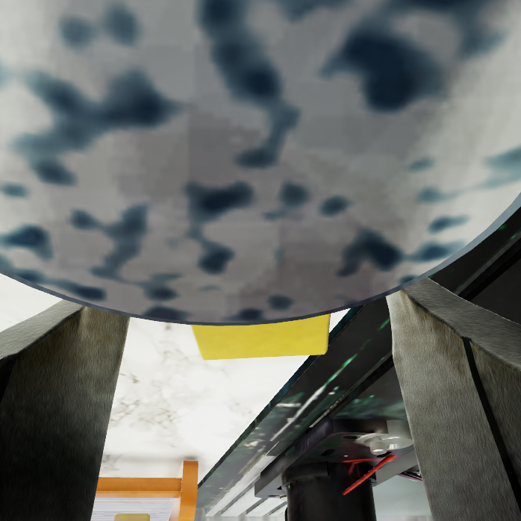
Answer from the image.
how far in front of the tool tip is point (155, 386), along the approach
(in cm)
0.9 cm
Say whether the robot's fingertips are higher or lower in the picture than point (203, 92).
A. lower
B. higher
A
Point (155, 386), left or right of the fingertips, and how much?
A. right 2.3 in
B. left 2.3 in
B
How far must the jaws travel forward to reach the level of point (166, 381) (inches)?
0.4 in
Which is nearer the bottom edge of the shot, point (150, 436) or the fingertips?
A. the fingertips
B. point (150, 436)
B
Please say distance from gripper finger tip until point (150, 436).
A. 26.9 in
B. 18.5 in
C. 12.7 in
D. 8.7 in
D
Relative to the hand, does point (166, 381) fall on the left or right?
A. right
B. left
B
